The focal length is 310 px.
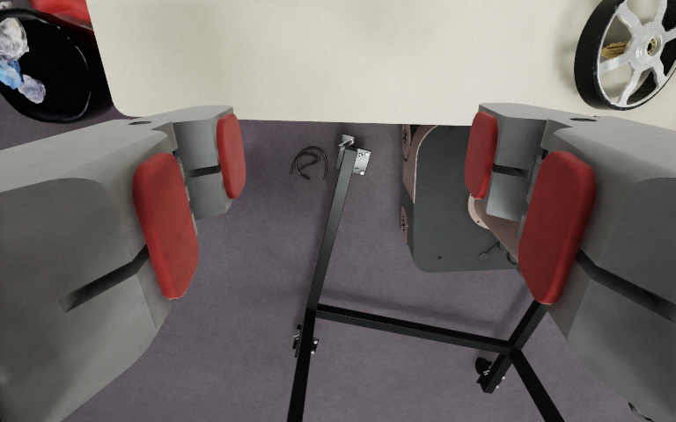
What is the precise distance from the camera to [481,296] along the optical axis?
1.340 m

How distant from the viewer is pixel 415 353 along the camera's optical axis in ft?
4.901

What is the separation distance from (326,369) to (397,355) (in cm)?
35.8

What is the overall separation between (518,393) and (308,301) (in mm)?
1250

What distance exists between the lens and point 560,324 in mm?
62

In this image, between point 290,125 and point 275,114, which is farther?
point 290,125

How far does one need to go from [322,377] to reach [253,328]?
45.4 centimetres

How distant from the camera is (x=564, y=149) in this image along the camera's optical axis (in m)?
0.066

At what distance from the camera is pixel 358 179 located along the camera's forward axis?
113.3cm

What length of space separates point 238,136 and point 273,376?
67.92 inches

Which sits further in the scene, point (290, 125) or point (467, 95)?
point (290, 125)

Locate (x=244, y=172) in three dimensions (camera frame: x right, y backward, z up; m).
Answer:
(-0.042, -0.139, 0.017)

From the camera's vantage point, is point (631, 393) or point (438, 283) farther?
point (438, 283)

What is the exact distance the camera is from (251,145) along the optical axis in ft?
3.578

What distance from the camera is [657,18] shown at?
21.3cm

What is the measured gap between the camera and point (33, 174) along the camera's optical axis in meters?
0.045

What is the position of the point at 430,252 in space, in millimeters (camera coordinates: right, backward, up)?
(288, -970, -130)
